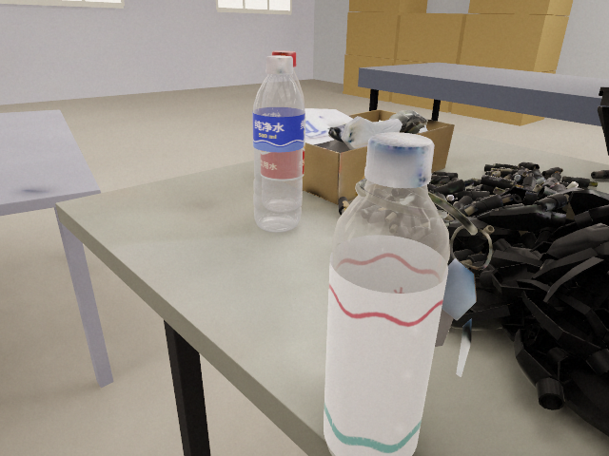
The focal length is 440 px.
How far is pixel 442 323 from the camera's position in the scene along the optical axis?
0.274m

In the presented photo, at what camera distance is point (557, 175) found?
790mm

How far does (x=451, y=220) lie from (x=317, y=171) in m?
0.259

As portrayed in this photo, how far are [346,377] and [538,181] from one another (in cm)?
55.8

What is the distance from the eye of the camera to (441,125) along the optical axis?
0.858 m

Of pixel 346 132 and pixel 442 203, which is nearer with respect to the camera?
pixel 442 203

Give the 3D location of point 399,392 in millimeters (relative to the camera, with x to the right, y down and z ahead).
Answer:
(53, 91, 242)

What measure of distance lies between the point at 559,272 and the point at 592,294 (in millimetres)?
35

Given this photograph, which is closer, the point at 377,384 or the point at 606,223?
the point at 377,384

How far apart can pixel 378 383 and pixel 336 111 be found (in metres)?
0.738

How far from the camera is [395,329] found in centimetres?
22.2

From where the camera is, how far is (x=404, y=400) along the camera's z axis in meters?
0.247

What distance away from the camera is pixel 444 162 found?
87.1cm

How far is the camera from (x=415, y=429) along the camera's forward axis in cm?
26.9

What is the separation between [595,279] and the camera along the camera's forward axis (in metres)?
0.380

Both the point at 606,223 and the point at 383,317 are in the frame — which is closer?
the point at 383,317

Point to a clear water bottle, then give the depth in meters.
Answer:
(270, 183), 0.569 meters

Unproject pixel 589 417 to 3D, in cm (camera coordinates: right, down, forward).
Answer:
(20.3, 13.5, 30.7)
